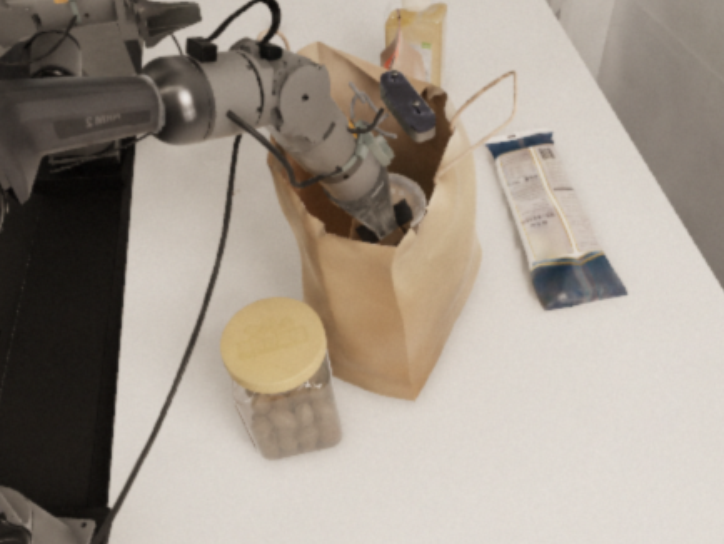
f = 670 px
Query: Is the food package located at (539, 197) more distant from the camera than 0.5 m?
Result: Yes
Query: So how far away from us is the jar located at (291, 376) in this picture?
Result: 0.562 m
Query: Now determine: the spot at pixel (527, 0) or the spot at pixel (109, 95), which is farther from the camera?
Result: The spot at pixel (527, 0)
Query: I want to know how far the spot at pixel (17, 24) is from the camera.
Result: 0.806 m
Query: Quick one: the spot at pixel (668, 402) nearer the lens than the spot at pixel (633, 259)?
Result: Yes
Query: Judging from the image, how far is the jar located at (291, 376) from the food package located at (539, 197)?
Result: 0.442 m
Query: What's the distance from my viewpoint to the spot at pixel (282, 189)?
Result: 0.574 m
